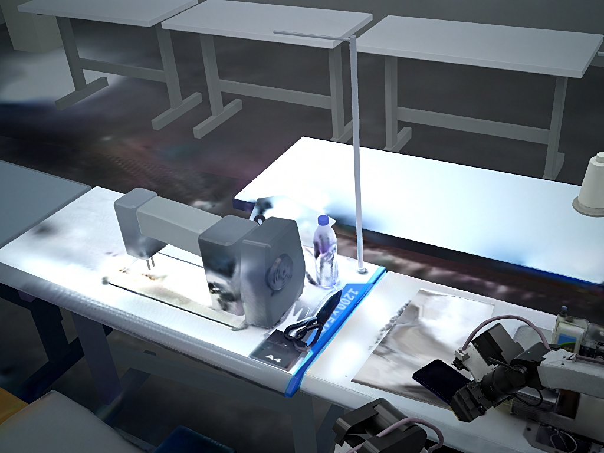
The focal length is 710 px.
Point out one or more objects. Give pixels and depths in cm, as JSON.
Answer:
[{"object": "clear water bottle", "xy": [327, 272], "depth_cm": 202.3}]

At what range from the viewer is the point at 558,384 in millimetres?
1231

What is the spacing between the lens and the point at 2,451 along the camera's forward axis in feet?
6.529

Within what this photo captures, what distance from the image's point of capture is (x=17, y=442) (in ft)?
6.610

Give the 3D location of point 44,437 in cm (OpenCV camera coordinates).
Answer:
(-73.8, 60.6, 202.1)

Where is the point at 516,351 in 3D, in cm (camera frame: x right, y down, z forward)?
(40.7, 23.7, 133.9)

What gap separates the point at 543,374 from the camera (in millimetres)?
1243

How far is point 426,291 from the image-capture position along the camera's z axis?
2011 mm

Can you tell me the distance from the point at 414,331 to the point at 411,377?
170 mm

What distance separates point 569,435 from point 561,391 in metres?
0.104

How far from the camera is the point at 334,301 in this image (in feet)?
6.539

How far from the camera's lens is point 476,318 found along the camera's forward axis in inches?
74.74

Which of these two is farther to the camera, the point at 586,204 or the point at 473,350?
the point at 586,204

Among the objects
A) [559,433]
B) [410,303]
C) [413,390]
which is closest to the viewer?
[559,433]

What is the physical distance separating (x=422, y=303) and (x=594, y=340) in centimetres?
55.6

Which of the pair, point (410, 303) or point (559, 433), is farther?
point (410, 303)

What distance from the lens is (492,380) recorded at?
138.4 cm

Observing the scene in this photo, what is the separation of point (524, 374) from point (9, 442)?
1.488m
